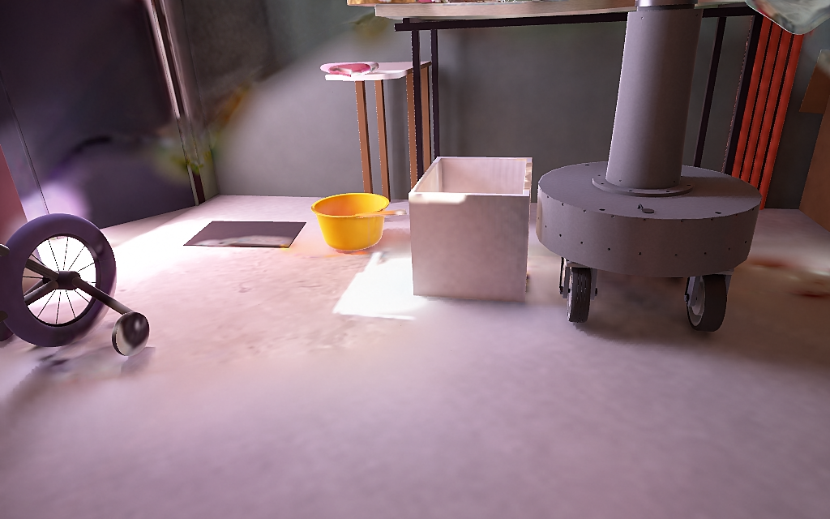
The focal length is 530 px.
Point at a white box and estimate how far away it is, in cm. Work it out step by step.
Pixel: (468, 259)
Edge pixels: (410, 224), (529, 230)
Span in the image = sqrt((529 - 410)**2 + (230 - 224)**2) = 119 px
Physical span ~ 33.1 cm
Depth = focal length * physical span / span in the image = 530 * 33.1 / 119 = 147.4 cm
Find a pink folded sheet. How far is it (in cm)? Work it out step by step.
Pixel: (339, 70)
Edge pixels: (323, 70), (377, 68)
Span in the image = sqrt((377 - 323)**2 + (70 - 68)**2) = 54 px
Physical span ~ 17.7 cm
Depth = focal length * physical span / span in the image = 530 * 17.7 / 54 = 173.7 cm
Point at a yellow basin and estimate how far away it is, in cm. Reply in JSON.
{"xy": [363, 222], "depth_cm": 186.4}
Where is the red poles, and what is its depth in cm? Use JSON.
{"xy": [764, 188], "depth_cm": 211.7}
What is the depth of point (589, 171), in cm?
155.1
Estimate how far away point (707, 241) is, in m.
1.181
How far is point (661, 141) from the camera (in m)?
1.285
